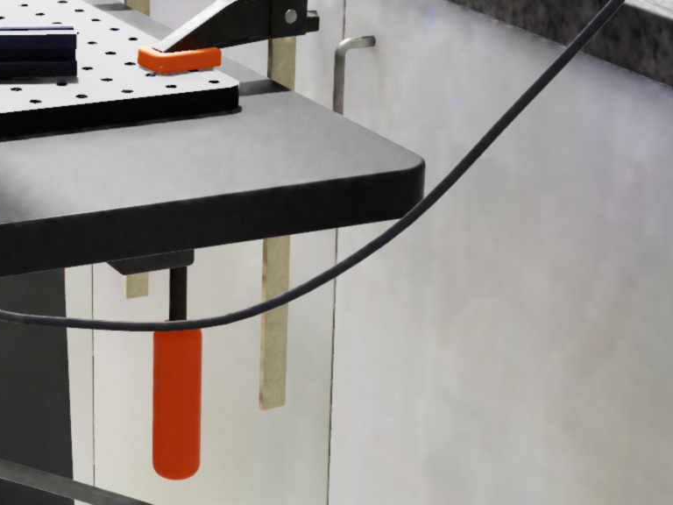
Query: Of the surface at <446, 99> and the surface at <230, 442>, which one is farther from the camera?
Result: the surface at <230, 442>
Query: Need the closer of the surface at <598, 231> and the surface at <79, 214> to the camera.
Result: the surface at <79, 214>
Query: For the log: distance between the surface at <598, 231> and the surface at <88, 85>?
Result: around 0.314 meters
Query: What's the depth to the surface at <88, 85>?
Result: around 1.051 meters
Query: depth from camera for the surface at <367, 299>
Result: around 1.428 meters
Query: How far does the surface at <53, 145> lie from the point of view of this shot?
Result: around 0.991 meters
